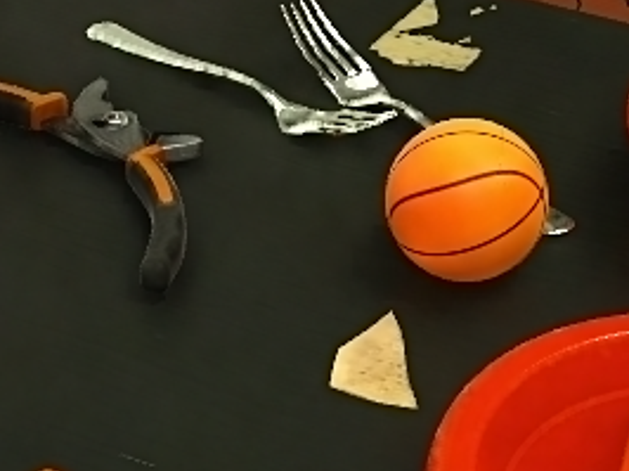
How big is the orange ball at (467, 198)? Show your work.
Physical span ≈ 6.1 cm
Endpoints: (409, 257), (524, 142)
Apparent span = √((524 − 409)² + (257 − 142)²) = 163 px
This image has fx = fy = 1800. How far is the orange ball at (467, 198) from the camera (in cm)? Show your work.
Depth = focal length × physical span ÷ apparent span = 1800 × 6.1 ÷ 163 = 67.4 cm
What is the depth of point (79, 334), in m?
0.65
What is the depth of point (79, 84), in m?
0.82
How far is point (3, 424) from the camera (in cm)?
60.9
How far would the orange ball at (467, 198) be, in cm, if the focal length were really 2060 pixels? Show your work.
Depth = focal length × physical span ÷ apparent span = 2060 × 6.1 ÷ 163 = 77.1 cm
